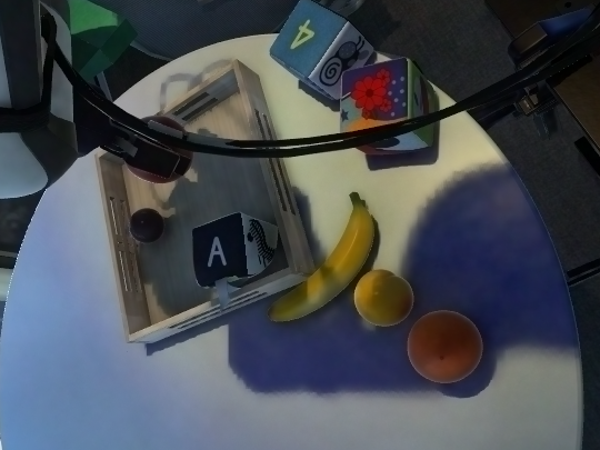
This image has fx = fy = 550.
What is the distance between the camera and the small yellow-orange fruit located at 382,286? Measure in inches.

About 22.5 inches.

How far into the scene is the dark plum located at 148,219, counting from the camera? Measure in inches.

Looks like 29.8 inches.

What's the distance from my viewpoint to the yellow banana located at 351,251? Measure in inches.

24.1 inches or so.

